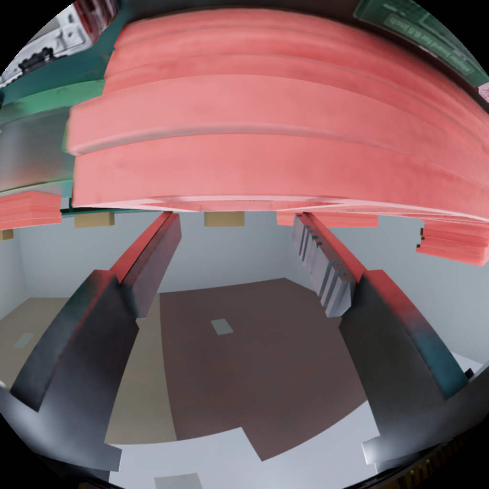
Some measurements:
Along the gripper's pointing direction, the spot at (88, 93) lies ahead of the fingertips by 0.072 m.
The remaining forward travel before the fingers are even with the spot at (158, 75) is 0.009 m.
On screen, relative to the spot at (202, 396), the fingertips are higher.
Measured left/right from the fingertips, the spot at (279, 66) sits 0.016 m right.
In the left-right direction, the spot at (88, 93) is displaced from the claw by 0.117 m left.
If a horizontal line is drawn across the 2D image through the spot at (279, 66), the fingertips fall below it.
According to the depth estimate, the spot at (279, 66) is 0.057 m from the camera.
